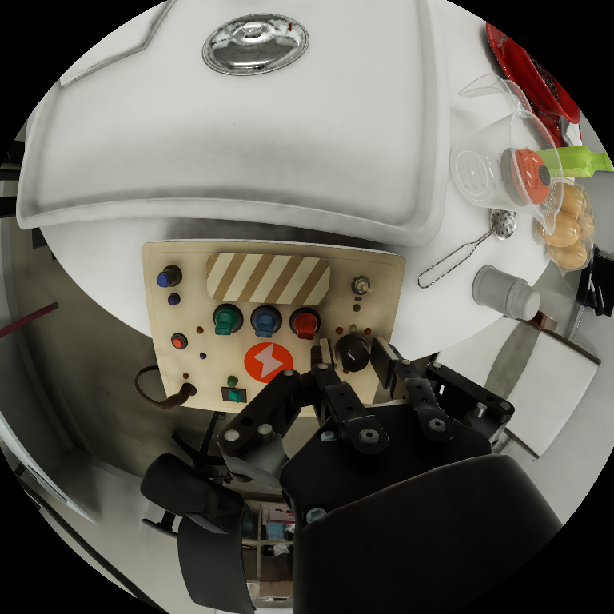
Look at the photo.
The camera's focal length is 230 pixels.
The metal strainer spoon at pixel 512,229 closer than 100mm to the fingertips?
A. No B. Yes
A.
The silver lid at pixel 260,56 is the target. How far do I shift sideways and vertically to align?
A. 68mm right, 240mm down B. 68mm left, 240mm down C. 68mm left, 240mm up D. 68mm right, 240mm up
C.
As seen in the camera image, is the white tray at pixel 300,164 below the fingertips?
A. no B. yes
A.
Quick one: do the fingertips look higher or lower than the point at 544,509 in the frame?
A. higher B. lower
A.
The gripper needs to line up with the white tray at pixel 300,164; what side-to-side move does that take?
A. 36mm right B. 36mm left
B.
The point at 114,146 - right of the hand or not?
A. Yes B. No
B.
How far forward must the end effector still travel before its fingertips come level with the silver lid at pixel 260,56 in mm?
7mm
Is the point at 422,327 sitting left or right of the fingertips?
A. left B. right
B.
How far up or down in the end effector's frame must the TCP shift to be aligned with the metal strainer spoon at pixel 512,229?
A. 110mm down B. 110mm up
B.
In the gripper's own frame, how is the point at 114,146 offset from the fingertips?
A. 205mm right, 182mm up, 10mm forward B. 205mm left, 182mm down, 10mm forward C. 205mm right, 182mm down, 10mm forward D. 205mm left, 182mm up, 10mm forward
D.
